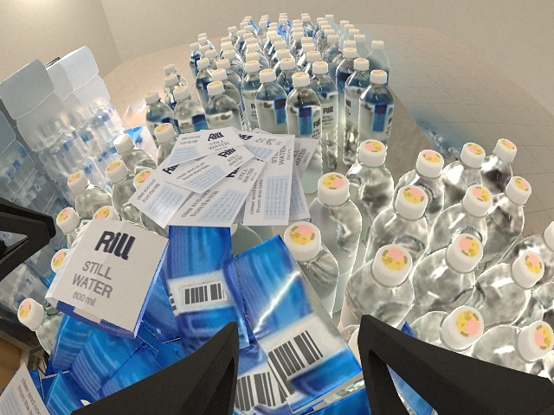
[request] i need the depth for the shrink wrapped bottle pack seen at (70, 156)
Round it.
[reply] 136 cm
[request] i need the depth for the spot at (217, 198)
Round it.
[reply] 22 cm
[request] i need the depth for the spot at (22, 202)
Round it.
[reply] 120 cm
